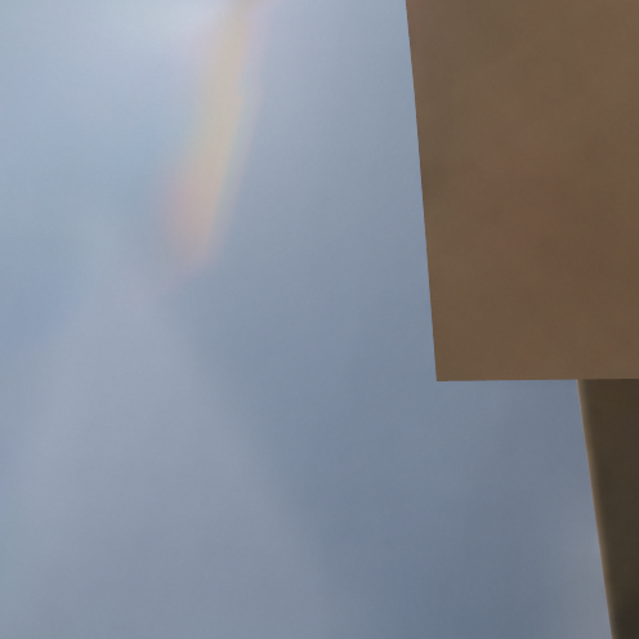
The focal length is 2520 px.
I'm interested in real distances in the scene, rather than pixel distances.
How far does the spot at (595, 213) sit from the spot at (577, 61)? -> 4.0 centimetres.
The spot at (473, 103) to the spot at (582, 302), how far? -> 6.0 centimetres.
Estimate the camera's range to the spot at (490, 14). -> 61.9 centimetres.
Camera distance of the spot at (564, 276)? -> 64.3 centimetres.
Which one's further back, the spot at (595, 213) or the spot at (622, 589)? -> The spot at (622, 589).
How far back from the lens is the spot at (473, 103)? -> 62.9 centimetres.
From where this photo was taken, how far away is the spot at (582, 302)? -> 64.5 centimetres.
